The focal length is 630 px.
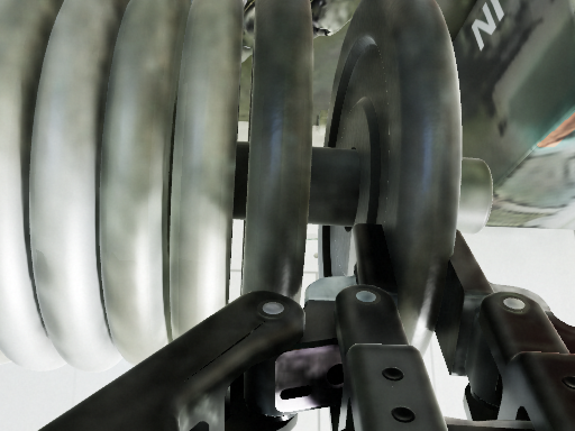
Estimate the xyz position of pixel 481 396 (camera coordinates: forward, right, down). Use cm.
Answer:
(12.8, 4.0, 3.7)

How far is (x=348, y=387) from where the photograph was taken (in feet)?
0.325

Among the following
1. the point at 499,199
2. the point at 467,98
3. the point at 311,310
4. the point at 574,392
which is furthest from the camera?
the point at 467,98

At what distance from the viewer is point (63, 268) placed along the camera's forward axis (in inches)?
5.74

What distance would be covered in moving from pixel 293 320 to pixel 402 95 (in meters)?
0.064

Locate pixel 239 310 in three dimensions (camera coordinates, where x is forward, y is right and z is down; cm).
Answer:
(11.7, -0.9, 1.8)

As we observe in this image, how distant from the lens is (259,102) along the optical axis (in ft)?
0.474

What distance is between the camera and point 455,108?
0.146 m

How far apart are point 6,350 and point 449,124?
12.6 centimetres

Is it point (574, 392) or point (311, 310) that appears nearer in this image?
point (574, 392)

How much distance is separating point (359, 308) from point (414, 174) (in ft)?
0.128

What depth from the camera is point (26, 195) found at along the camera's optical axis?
14.6cm

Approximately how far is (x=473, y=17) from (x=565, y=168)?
493 mm

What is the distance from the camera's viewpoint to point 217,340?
0.108 metres

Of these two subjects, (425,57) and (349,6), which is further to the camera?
(349,6)

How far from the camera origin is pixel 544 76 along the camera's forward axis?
124.5 cm

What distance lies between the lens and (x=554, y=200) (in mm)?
1515
